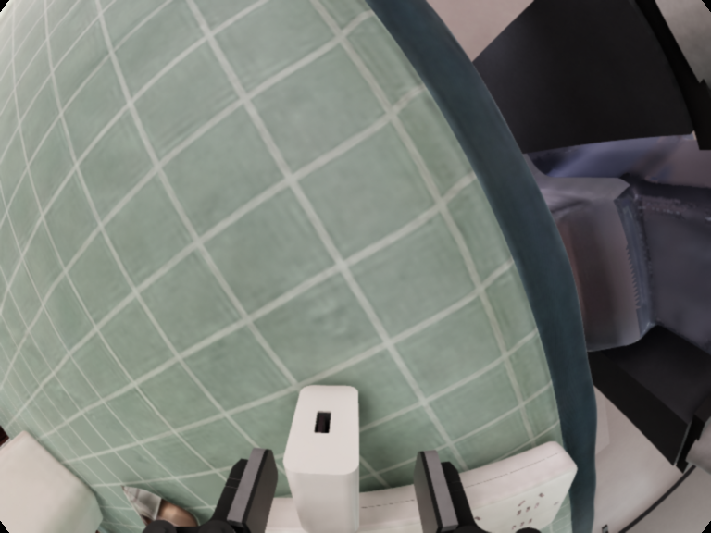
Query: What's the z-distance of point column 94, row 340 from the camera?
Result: 5.0 inches
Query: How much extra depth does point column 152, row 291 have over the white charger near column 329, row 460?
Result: 1.3 inches
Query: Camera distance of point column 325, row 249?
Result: 4.5 inches
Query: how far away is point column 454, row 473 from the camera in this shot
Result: 3.5 inches
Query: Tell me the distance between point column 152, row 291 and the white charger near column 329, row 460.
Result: 4.2 inches
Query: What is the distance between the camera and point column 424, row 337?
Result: 4.9 inches
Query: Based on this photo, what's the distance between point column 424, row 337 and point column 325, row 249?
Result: 2.2 inches
